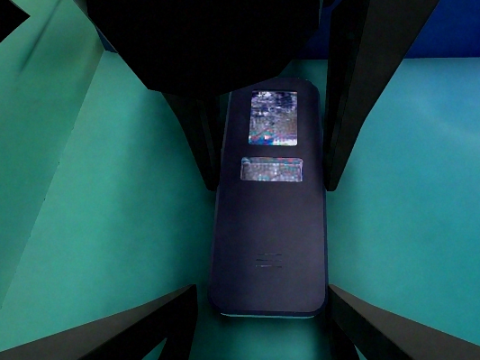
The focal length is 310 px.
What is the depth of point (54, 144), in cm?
18.0
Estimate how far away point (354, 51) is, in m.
0.093
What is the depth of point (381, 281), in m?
0.134
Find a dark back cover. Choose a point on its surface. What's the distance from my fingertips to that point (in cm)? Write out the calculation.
Where the fingertips would meet: at (261, 298), depth ≈ 12.2 cm
Dark back cover: at (242, 207), depth ≈ 13.0 cm
Forward = object depth − fingertip depth = 13.0 − 12.2 = 0.8 cm
Right of the fingertips ≈ -0.8 cm
Down from the fingertips ≈ -3.5 cm
Straight-line distance = √(forward² + right² + down²) = √(0.8² + (-0.8)² + (-3.5)²) = 3.7 cm
